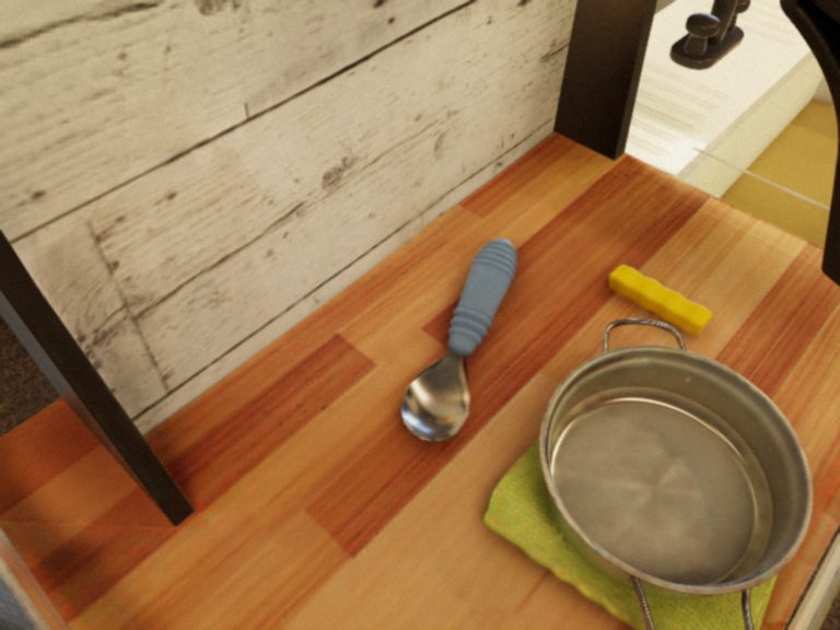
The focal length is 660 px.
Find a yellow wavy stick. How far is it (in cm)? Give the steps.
Position in the image: (660, 303)
Edges: (611, 273), (707, 325)
Apparent span = sqrt((707 - 611)**2 + (325 - 273)**2) = 109 px
Physical span ~ 5.3 cm
Distance = focal length * physical span / apparent span = 660 * 5.3 / 109 = 32.1 cm
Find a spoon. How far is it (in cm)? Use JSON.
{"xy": [435, 418], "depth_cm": 29.7}
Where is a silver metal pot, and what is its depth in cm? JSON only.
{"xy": [668, 432], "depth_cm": 28.3}
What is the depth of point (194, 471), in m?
0.282
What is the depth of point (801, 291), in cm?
35.2
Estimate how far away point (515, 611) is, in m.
0.247
